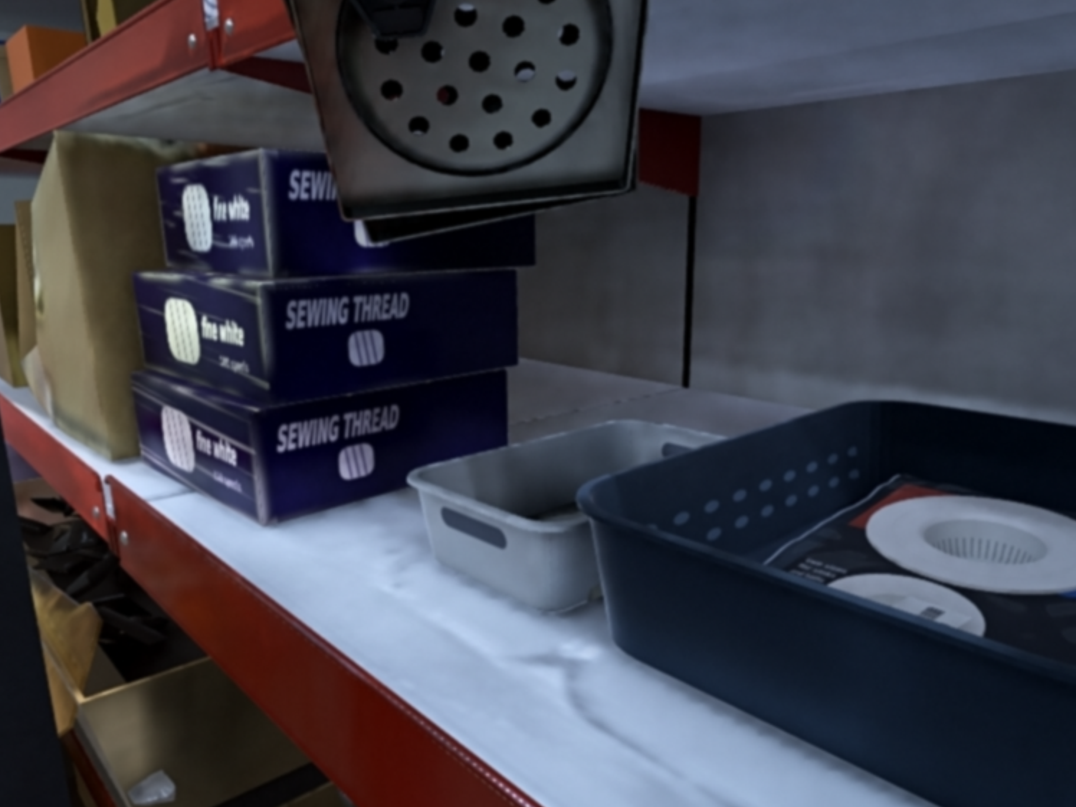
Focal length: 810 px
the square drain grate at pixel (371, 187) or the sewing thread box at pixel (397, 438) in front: square drain grate
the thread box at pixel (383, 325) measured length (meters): 0.286
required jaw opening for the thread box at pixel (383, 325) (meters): 0.072
